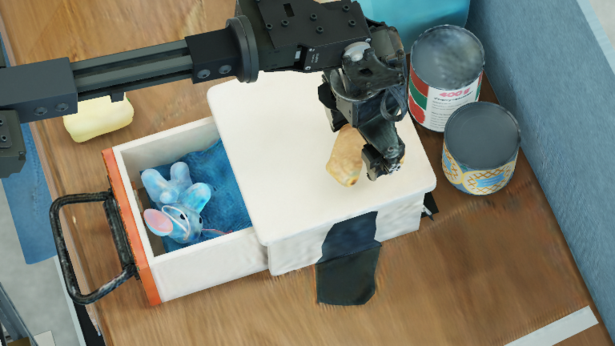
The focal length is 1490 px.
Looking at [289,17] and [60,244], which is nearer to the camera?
[289,17]

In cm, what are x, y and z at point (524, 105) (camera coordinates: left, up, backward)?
(-18.4, 5.7, -126.2)

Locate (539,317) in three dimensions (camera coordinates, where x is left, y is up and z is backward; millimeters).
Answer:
(-193, -120, -1241)

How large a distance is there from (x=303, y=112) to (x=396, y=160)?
12.8 centimetres

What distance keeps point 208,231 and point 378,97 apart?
21.4cm

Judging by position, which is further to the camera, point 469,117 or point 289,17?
point 469,117

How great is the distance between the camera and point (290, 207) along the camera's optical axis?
1.181 metres

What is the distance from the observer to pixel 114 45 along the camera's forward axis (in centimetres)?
136.8

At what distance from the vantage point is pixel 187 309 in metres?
1.255

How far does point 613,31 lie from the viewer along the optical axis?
83.34 inches

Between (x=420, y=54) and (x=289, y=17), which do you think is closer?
(x=289, y=17)

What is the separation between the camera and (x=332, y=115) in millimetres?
1161

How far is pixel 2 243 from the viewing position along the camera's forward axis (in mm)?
2008

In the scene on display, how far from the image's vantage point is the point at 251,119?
1.216 meters

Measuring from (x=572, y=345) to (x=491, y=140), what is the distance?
18.3 centimetres

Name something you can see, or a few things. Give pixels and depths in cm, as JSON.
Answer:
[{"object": "drawer", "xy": [167, 147], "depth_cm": 124.9}, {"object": "short tin can", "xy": [483, 148], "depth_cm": 125.3}, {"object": "small blue plush elephant", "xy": [178, 220], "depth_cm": 121.0}]

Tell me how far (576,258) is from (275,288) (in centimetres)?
25.5

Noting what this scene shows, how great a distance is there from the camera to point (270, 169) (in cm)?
119.6
